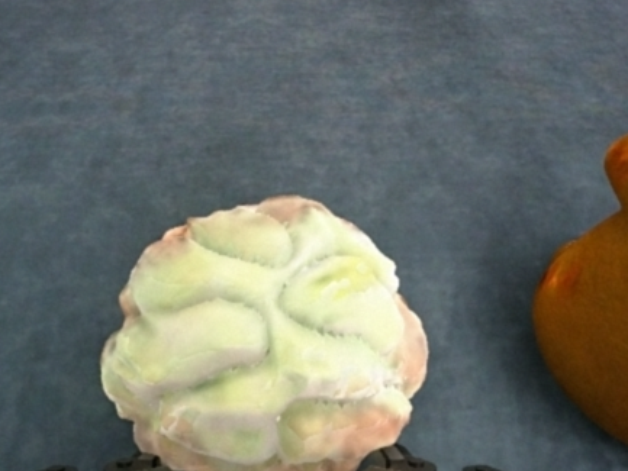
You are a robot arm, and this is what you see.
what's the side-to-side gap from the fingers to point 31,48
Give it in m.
0.213 left
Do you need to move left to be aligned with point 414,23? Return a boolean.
False
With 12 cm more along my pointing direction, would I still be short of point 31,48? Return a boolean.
True
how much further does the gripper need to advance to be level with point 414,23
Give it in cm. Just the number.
18.3
